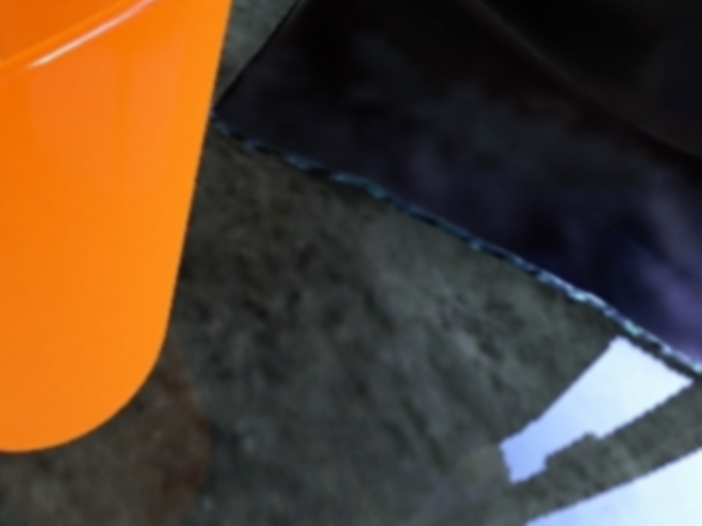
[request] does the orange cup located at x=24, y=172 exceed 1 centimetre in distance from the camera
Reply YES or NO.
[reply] YES.
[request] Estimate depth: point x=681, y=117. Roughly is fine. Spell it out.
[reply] Thirteen centimetres.
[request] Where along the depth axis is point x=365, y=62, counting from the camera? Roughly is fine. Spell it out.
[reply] Sixteen centimetres.
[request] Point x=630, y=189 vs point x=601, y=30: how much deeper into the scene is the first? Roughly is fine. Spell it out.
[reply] Three centimetres.
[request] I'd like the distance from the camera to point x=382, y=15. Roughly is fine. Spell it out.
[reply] Eighteen centimetres.
